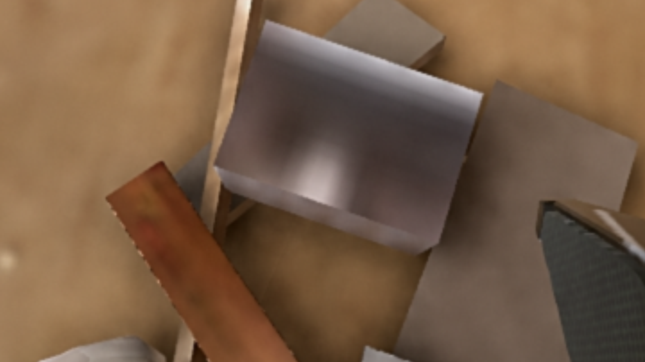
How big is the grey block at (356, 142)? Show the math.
True size ≈ 5.1 cm
Opposite edges: (236, 102), (458, 177)
Size in the image = √((458 - 236)² + (177 - 102)²) = 234 px
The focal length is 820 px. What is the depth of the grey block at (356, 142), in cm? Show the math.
Depth = focal length × true size / size in the image = 820 × 5.1 / 234 = 17.9 cm
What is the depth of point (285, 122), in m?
0.178
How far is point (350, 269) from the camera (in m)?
0.210
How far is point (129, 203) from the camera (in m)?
0.192
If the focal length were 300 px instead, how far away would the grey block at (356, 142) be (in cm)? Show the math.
Depth = focal length × true size / size in the image = 300 × 5.1 / 234 = 6.5 cm
